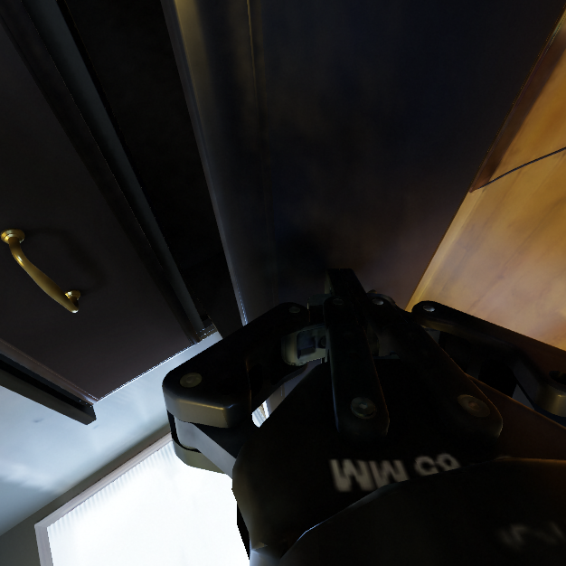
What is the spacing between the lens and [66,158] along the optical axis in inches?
10.52

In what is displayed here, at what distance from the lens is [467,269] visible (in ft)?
3.805

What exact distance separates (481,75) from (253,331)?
147 mm

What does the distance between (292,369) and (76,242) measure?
0.303 metres

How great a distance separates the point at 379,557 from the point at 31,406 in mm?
1534

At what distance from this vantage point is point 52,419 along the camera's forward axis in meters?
1.322

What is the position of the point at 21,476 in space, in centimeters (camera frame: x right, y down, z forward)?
(-114.4, 84.3, 147.0)

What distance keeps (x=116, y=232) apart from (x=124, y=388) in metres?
1.346

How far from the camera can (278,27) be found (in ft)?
0.226

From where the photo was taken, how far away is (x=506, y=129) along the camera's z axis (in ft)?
2.447

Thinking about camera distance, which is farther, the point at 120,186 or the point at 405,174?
the point at 120,186

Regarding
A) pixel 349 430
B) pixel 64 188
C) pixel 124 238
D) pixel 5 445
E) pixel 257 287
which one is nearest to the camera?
pixel 349 430

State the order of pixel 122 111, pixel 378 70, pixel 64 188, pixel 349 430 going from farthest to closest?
pixel 122 111 → pixel 64 188 → pixel 378 70 → pixel 349 430

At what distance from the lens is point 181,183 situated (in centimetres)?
51.8

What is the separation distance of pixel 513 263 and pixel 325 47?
118.4 cm

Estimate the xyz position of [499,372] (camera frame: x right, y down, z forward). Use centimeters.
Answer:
(8.0, 3.2, 11.4)

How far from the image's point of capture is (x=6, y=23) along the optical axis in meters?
0.196

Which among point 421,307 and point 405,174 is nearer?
point 421,307

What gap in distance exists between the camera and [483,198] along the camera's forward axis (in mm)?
969

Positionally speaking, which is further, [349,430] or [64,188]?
[64,188]

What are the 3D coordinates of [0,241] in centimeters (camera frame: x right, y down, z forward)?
(-25.1, -3.8, 28.5)

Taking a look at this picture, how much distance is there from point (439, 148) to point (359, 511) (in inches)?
6.39

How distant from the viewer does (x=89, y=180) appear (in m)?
0.290
